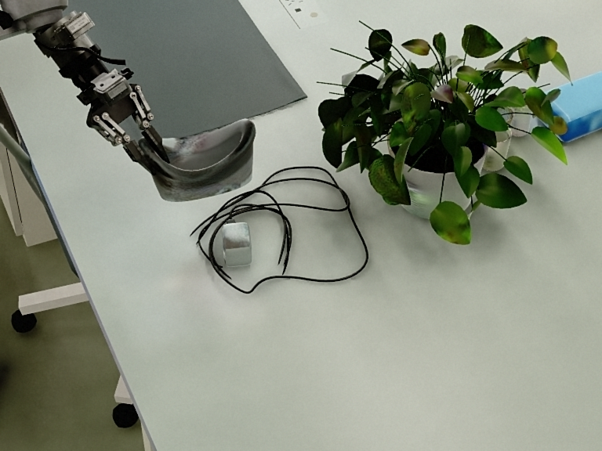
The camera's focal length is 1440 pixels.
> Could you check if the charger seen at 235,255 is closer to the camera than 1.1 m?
No.
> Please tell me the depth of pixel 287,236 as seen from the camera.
Roughly 2.32 m from the viewpoint.
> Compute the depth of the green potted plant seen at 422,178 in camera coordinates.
Maybe 2.28 m.
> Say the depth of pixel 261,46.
Roughly 2.71 m from the viewpoint.
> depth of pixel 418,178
2.29 m or so.
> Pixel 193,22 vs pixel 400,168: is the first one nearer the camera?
No.
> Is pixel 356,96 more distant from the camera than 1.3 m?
Yes.
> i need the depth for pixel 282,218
Depth: 2.35 m.
